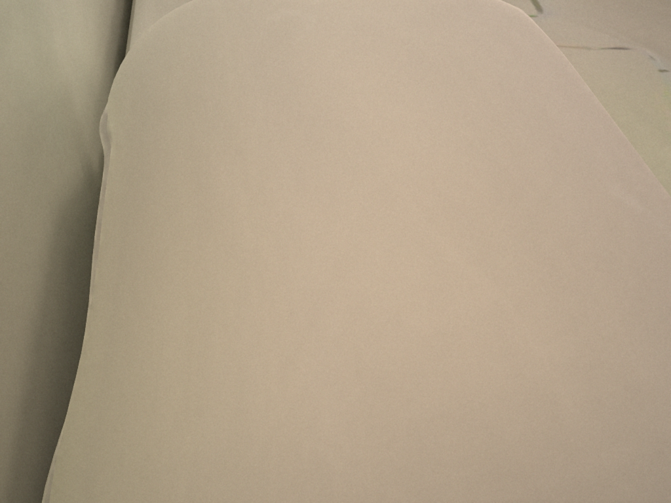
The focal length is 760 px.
Operator: Does the surface at (237,194) fall at a range of less than 700 millimetres from the camera? Reply YES or NO.
Robot: YES
Operator: Does the surface at (527,288) fall at a range of less than 500 millimetres from the camera? Reply YES or NO.
Robot: YES
Operator: Does the surface at (115,472) fall at a range of less than 580 millimetres from the camera? Reply YES or NO.
Robot: YES
Operator: Does the surface at (604,496) fall at a range of less than 400 millimetres from the camera? Reply YES or NO.
Robot: YES
Operator: Does the surface at (575,226) fall at a range of less than 200 millimetres from the camera? Reply YES or NO.
Robot: NO
Operator: Does the surface at (624,359) fall at a range of less than 400 millimetres from the camera? Reply YES or NO.
Robot: YES
